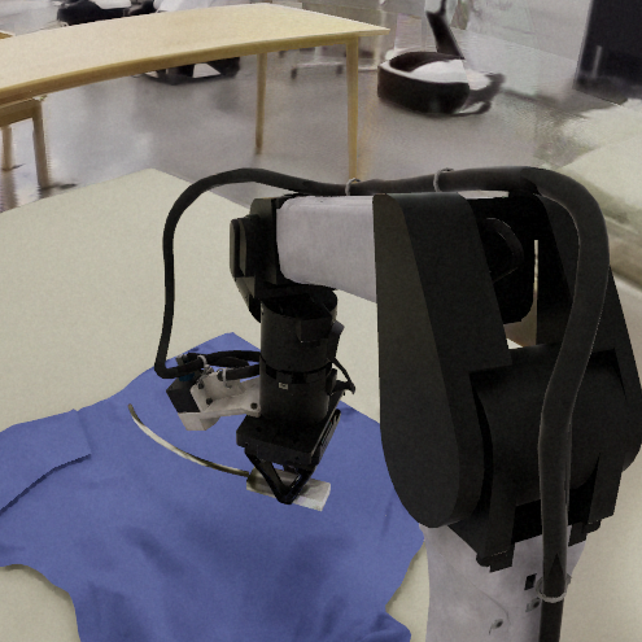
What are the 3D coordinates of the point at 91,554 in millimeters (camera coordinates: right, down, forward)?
(-217, 219, 580)

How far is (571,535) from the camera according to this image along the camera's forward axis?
25.0cm

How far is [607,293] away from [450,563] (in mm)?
125

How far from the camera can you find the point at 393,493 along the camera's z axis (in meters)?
0.70

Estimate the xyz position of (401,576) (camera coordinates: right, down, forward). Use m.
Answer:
(0.079, 0.244, 0.607)

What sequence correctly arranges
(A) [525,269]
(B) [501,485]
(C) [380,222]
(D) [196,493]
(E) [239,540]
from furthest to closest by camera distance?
(D) [196,493] > (E) [239,540] > (A) [525,269] > (C) [380,222] > (B) [501,485]

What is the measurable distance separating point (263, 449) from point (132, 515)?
0.654 feet

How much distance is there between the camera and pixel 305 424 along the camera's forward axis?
1.734 ft

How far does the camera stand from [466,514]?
22.7cm

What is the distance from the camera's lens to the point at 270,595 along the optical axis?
569mm

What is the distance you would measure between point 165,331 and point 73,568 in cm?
24.7

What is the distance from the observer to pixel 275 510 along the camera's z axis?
0.66 m

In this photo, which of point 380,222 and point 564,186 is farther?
point 380,222

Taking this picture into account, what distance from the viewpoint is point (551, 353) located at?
250 mm

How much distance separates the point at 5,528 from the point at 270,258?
16.10 inches

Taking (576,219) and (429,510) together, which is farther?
(429,510)

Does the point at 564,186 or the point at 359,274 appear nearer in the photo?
the point at 564,186

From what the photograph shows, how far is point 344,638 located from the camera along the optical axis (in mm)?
536

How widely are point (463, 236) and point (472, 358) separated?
0.147 feet

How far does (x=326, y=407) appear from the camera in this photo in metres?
0.54

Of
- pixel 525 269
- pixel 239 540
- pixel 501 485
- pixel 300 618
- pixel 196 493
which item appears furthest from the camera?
pixel 196 493

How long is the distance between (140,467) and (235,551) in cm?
15.3

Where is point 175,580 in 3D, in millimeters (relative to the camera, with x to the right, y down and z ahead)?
(-131, 234, 564)
